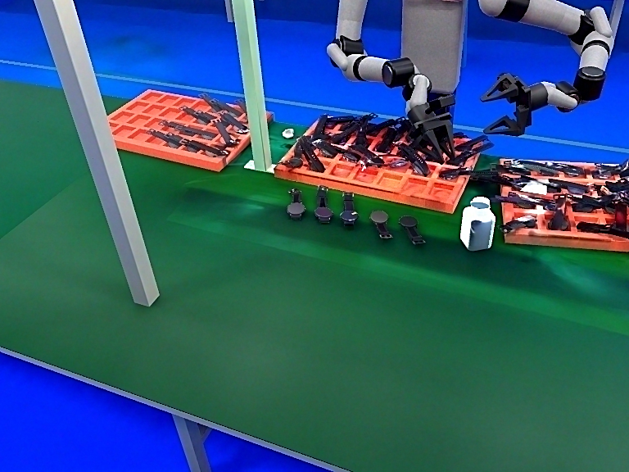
I'd like the distance from the camera to the dark wristwatch near (349, 221). Answer in feet. Number only. 4.8
From where this photo was taken, how far away is the orange tray near (151, 119)? Answer in feet. Number only. 6.3
Figure out whether the spot at pixel (57, 54) or the pale green post near (245, 8) is nearer the camera. spot at pixel (57, 54)
Between the spot at pixel (338, 142) and the spot at pixel (423, 151), which is at greater depth? spot at pixel (338, 142)
I want to know how far the white bottle near (472, 238) is from the camera. Answer in feet. Number only. 4.5
depth from camera for the spot at pixel (421, 148)
Answer in feet. Number only. 4.6
